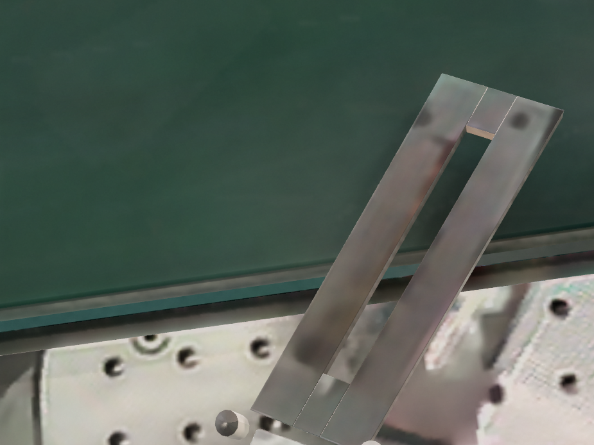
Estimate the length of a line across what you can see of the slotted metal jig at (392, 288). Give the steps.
Physical size ~ 12.1 cm
Edge pixels: (311, 434), (502, 91)
Size in pixels = sqrt((502 - 311)**2 + (434 - 91)**2) = 393 px
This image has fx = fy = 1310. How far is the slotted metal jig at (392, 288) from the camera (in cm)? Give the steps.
Depth = focal length * physical size / size in pixels = 1310 * 12.1 / 393 = 40.3 cm
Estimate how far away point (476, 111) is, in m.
0.412
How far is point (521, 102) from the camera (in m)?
0.412
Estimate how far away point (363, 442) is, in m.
0.381
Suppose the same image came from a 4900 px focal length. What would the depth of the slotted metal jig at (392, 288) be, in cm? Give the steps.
Depth = focal length * physical size / size in pixels = 4900 * 12.1 / 393 = 150.9 cm
